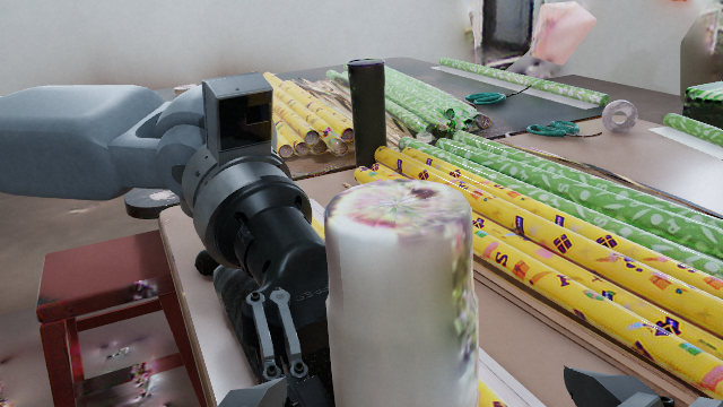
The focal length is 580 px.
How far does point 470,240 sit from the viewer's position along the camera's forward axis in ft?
0.744

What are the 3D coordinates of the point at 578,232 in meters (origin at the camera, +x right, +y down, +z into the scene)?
(0.237, 0.031, 0.632)

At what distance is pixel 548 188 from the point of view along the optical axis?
30.05 inches

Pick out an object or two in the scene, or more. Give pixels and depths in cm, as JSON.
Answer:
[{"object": "dark tumbler", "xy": [362, 83], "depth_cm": 91.3}, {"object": "white flask", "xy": [376, 271], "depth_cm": 21.3}, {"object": "yellow tube", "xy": [705, 313], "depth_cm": 48.7}]

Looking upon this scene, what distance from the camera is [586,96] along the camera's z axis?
1304 millimetres

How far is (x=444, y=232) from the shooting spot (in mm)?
212

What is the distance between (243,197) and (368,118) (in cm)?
59.0

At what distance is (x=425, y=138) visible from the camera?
1118 millimetres

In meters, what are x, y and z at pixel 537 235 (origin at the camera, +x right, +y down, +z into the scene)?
(0.196, 0.036, 0.646)

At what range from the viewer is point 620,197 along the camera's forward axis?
0.689 meters

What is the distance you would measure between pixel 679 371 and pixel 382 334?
0.355 m

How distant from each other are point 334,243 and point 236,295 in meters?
0.377

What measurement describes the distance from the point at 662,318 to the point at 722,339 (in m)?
0.048

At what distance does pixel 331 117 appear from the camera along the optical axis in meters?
1.145

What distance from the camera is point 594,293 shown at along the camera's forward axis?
0.549m

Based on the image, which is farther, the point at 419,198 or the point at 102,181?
the point at 102,181

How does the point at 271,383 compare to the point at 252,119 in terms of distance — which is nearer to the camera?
the point at 271,383

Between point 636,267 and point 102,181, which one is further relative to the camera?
point 636,267
